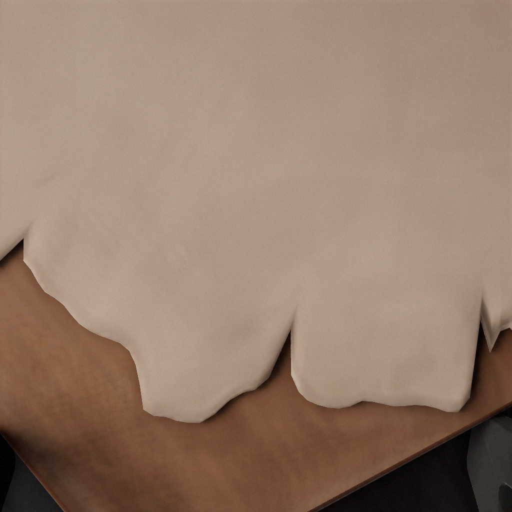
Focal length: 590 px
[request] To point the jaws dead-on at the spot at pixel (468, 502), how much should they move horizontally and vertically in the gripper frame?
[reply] Shift it 0.052 m to the right and 0.025 m down.
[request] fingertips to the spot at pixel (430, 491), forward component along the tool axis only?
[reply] Estimated 0.009 m.
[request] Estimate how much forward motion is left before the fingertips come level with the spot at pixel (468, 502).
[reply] Close to 0.009 m.
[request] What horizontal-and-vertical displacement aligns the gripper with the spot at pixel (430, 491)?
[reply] Correction is 0.043 m to the right and 0.022 m down.
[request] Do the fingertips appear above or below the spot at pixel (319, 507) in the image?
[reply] In the image, the fingertips are above the spot at pixel (319, 507).
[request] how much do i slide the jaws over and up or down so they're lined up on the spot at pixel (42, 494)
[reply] 0.045 m to the left and 0.022 m down, then it's aligned.
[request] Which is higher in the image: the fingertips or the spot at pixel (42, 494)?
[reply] The fingertips are higher in the image.
